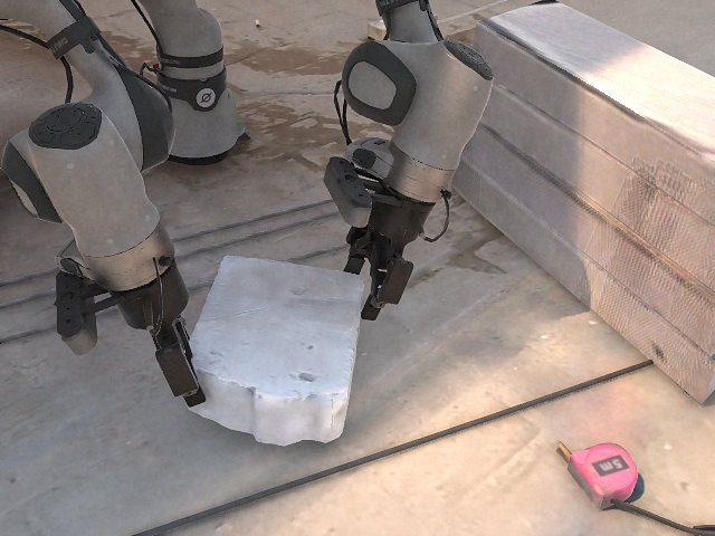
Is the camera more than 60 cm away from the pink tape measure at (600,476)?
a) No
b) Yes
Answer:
b) Yes
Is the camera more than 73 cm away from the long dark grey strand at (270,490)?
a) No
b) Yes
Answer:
b) Yes
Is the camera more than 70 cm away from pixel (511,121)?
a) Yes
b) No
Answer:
a) Yes
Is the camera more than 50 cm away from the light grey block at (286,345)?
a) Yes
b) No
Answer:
a) Yes
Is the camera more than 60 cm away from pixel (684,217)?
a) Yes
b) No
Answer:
a) Yes
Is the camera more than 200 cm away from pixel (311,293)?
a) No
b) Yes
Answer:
a) No
